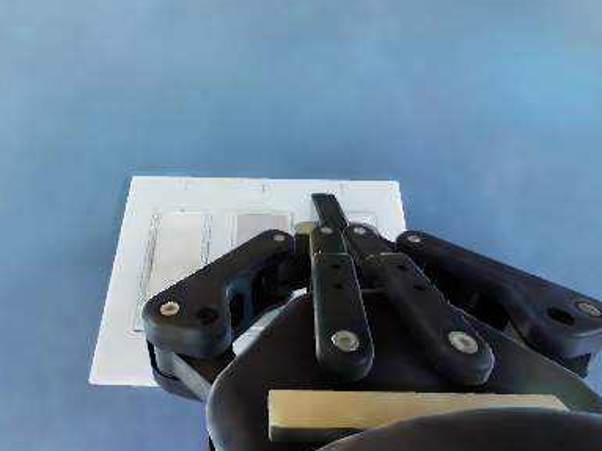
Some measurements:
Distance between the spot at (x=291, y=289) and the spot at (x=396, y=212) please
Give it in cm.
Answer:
9.6
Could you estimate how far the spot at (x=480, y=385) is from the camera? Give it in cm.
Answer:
7.5
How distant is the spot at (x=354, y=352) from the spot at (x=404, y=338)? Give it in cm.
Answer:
2.0
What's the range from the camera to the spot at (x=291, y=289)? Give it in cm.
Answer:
12.3
